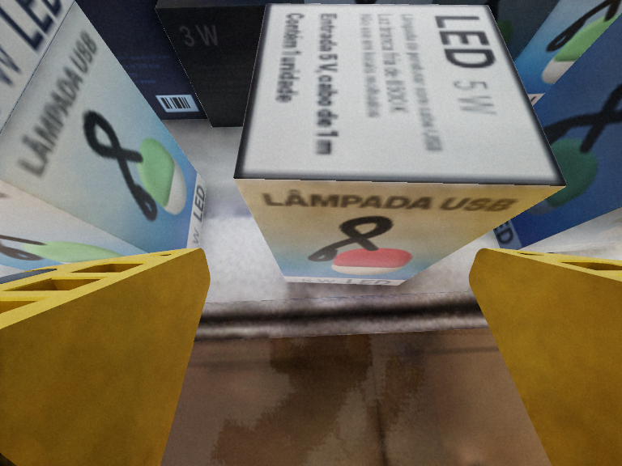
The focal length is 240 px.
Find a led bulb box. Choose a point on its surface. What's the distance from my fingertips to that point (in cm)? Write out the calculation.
Where the fingertips would meet: pixel (341, 260), depth ≈ 8.4 cm
Led bulb box: pixel (335, 191), depth ≈ 4.7 cm
Forward = object depth - fingertip depth = 4.7 - 8.4 = -3.7 cm
Right of the fingertips ≈ -0.6 cm
Down from the fingertips ≈ -1.7 cm
Straight-line distance = √(forward² + right² + down²) = √((-3.7)² + (-0.6)² + (-1.7)²) = 4.1 cm
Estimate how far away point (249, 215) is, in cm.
14.8
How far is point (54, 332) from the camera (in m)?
0.033
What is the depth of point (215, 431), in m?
0.186
